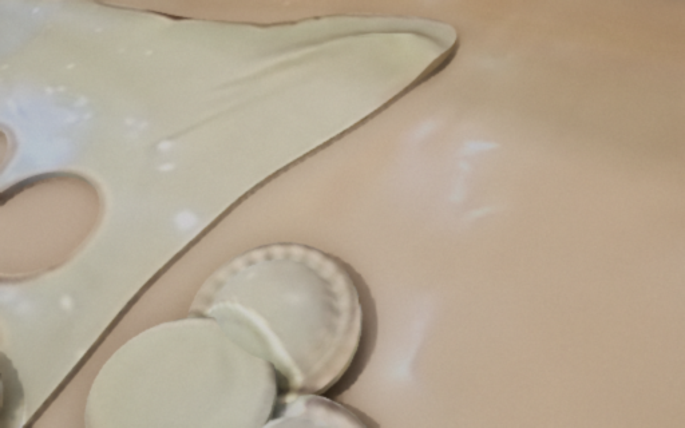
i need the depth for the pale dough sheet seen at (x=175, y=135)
9.6 inches
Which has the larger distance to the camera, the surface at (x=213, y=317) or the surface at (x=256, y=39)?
the surface at (x=256, y=39)
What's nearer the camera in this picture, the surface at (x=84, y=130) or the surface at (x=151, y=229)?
the surface at (x=151, y=229)
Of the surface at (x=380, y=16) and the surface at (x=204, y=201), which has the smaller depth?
the surface at (x=204, y=201)
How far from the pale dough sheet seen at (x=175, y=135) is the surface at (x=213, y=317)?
3.2 inches
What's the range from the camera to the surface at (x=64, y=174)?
9.5 inches
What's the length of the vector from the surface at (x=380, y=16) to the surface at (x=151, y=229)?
4.7 inches
